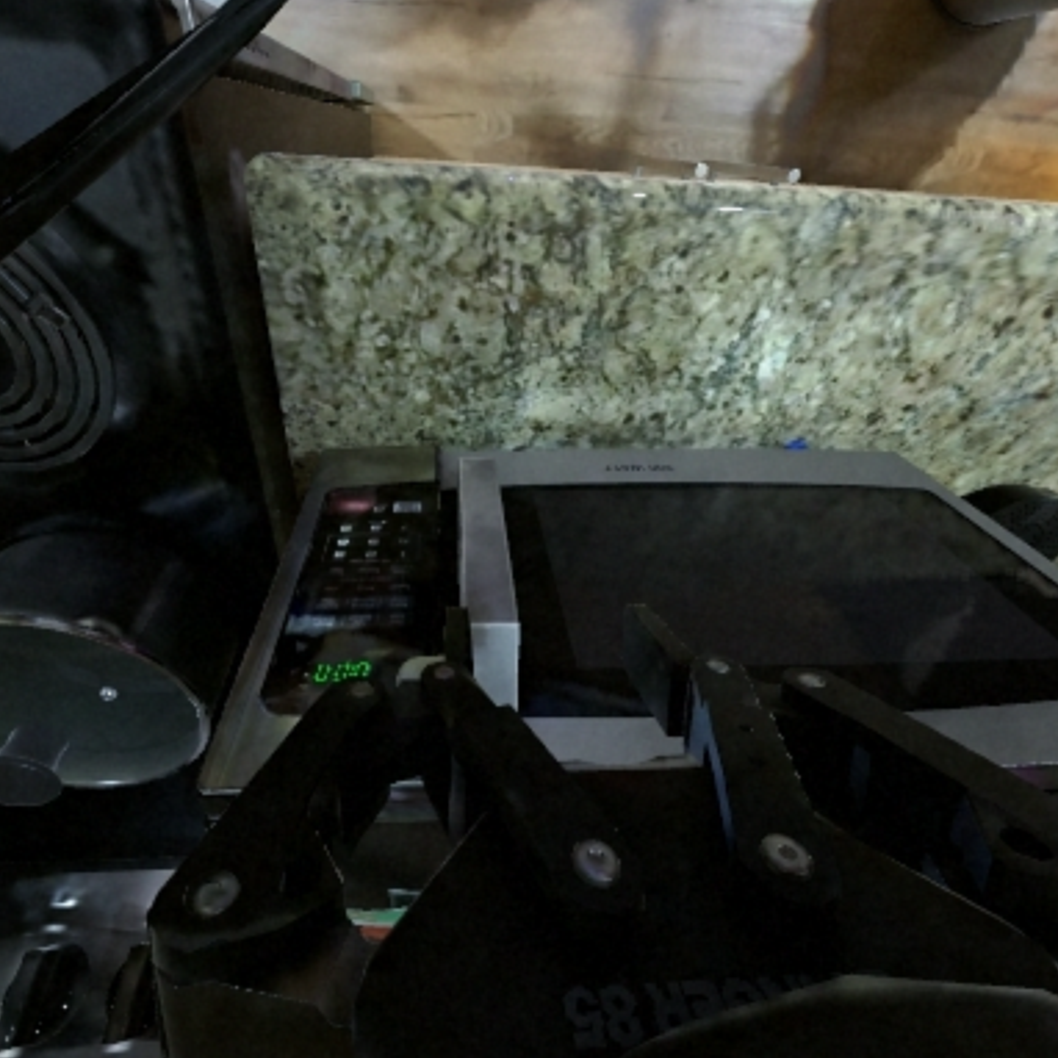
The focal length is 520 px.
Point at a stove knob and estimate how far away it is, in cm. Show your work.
Position in the image: (48, 1006)
Edges: (8, 986), (71, 1017)
Apparent span = √((71 - 8)² + (1017 - 986)²) = 70 px
Actual span ≈ 4.8 cm
Distance = focal length × actual span / apparent span = 520 × 4.8 / 70 = 35.7 cm
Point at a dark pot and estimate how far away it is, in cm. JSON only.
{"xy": [162, 585], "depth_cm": 37.8}
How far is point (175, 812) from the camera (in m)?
0.48
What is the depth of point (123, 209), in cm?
28.5
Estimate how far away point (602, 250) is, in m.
0.36
